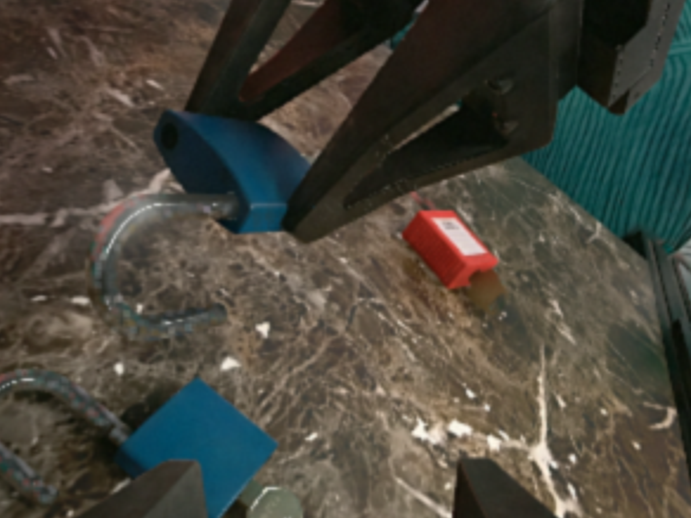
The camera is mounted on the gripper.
Measured from the fingertips, the red padlock at [446, 244] is 0.288 m away.
Measured from the fingertips, the blue padlock at [138, 452] is 0.108 m away.
Measured from the fingertips, point [190, 76] is 0.336 m away.
